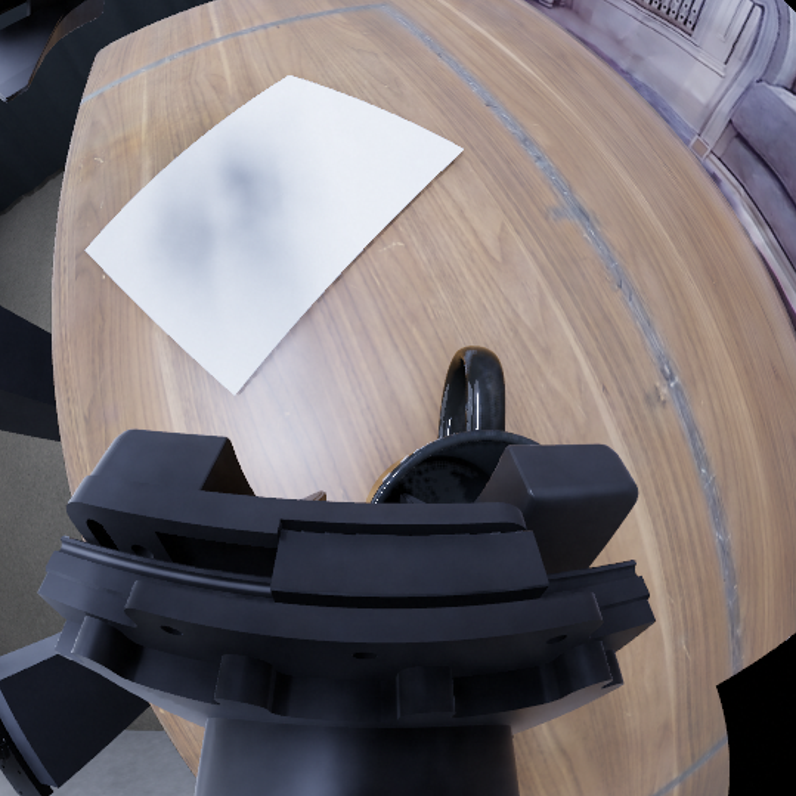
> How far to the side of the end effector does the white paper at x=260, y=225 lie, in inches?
3.2 in to the left
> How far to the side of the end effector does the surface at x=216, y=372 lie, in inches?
3.9 in to the left
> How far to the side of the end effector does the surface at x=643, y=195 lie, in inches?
10.9 in to the right
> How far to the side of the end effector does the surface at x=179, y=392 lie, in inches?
5.1 in to the left
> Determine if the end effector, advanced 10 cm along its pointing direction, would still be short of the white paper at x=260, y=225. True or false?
True
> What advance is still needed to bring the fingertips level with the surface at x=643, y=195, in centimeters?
24.3 cm
